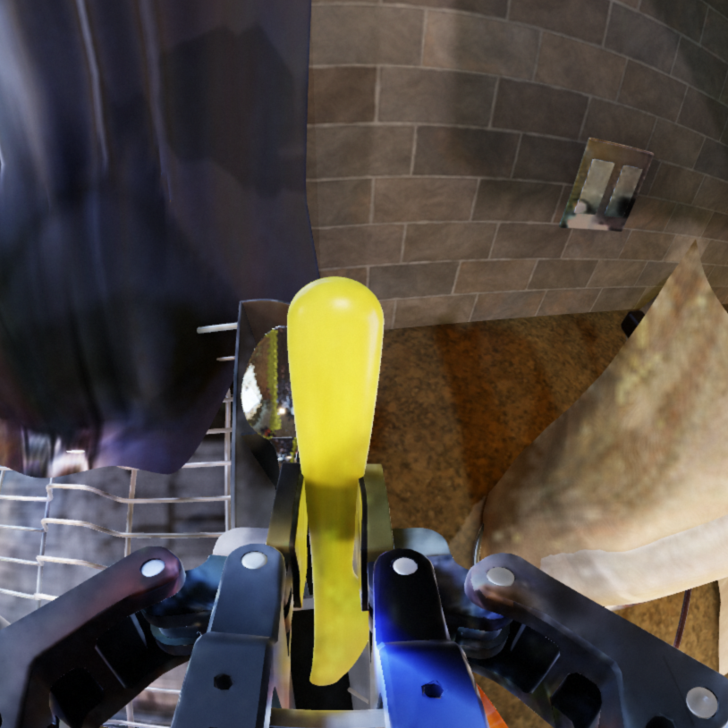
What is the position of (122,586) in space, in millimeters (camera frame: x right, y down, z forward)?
(-43, 41, 56)

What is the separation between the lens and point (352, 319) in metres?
0.091

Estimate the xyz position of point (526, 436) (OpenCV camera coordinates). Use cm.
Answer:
(16.8, 7.5, 38.7)

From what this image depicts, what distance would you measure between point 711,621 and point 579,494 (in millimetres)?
330

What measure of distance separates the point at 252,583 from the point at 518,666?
0.194 ft

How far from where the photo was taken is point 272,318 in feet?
0.947

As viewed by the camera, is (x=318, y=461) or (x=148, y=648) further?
(x=318, y=461)

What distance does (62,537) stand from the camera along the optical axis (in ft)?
0.893

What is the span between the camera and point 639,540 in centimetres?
14.3

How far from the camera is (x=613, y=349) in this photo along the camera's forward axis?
1.546 feet

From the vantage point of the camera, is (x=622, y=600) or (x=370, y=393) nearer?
(x=370, y=393)

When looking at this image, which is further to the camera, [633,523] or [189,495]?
[189,495]

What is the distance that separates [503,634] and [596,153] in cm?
41.0

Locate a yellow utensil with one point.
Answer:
(321, 349)

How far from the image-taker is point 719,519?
0.103m

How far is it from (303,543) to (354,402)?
0.038 meters

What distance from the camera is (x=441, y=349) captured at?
1.491ft

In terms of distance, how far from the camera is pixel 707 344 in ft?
0.335
